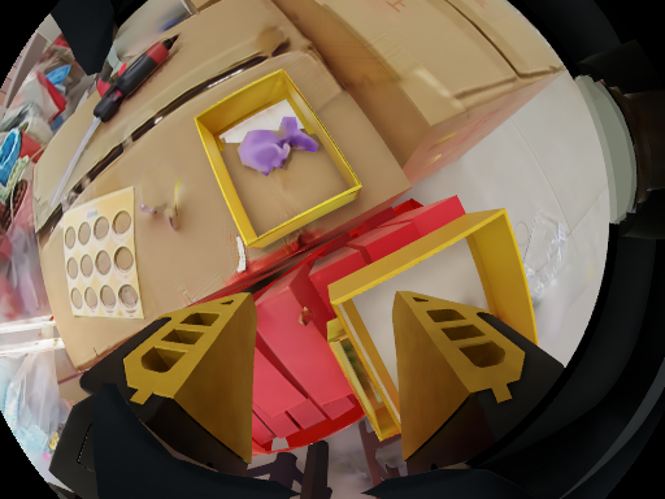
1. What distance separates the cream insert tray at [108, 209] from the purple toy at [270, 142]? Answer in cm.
roughly 28.3 cm
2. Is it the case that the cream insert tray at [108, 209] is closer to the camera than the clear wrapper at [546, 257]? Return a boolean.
True
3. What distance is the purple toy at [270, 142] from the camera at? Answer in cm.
Its depth is about 26.3 cm.
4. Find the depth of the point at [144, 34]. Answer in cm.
I'd say 32.2 cm.
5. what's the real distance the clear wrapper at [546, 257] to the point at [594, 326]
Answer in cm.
I get 84.6 cm.
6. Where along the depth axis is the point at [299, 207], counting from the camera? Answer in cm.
27.7 cm.
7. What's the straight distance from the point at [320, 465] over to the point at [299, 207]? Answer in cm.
Around 60.7 cm.
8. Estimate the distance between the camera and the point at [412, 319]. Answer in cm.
7.4 cm, roughly.
